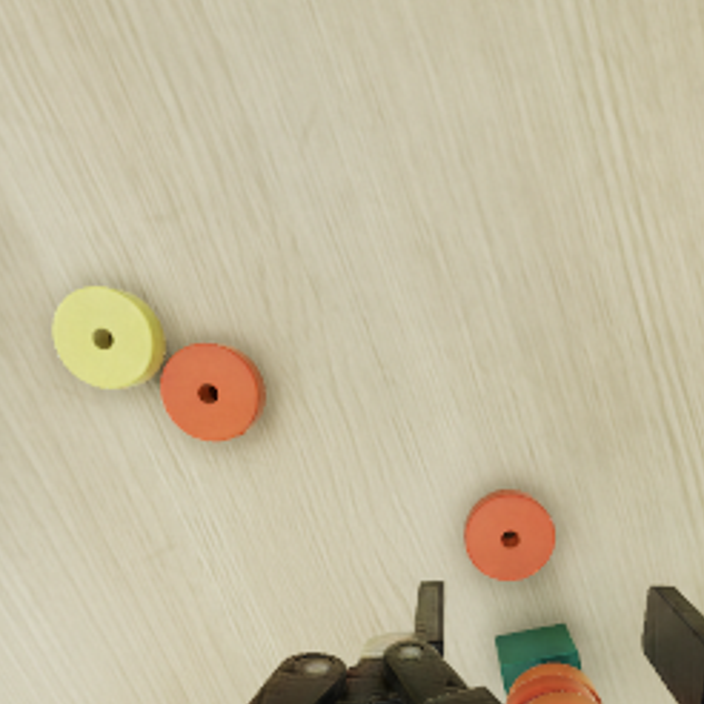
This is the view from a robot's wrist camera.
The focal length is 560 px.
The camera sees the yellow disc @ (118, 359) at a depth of 226 mm.
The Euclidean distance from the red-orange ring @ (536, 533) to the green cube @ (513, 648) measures 49 mm.
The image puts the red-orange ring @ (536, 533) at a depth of 201 mm.
